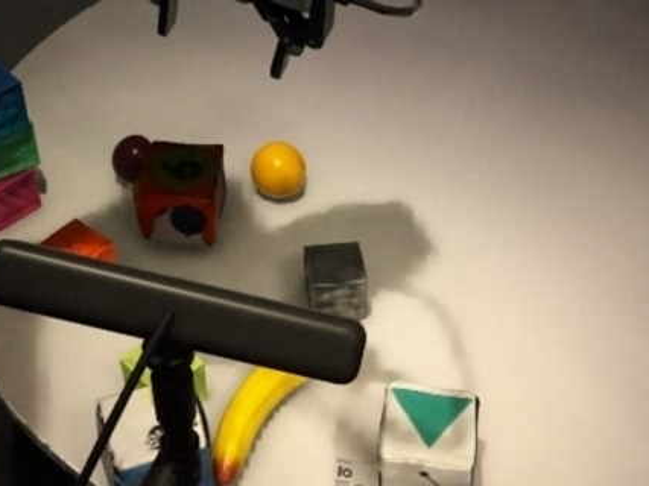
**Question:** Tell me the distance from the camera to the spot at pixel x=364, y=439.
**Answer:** about 105.8 centimetres

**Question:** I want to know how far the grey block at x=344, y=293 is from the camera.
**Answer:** about 113.1 centimetres

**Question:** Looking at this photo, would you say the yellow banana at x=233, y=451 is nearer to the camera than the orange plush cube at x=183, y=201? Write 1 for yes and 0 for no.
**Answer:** 1

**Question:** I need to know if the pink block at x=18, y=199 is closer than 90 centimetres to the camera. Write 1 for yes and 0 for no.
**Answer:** 0

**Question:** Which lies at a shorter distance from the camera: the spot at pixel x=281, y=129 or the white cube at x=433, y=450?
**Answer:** the white cube at x=433, y=450

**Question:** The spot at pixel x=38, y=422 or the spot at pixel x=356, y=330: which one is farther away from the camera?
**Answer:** the spot at pixel x=38, y=422

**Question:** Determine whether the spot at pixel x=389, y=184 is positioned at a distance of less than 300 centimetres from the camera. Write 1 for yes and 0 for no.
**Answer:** 1

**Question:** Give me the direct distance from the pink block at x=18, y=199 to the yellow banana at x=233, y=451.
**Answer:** about 39.4 centimetres

